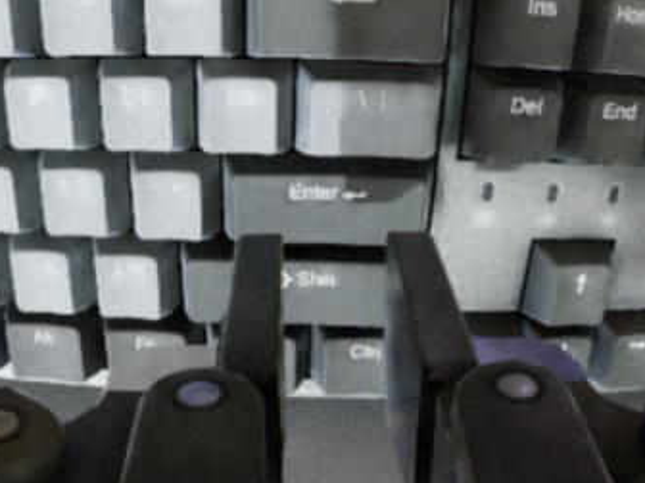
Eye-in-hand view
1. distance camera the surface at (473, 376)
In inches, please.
2.8 in
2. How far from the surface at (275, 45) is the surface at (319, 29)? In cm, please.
0.8 cm
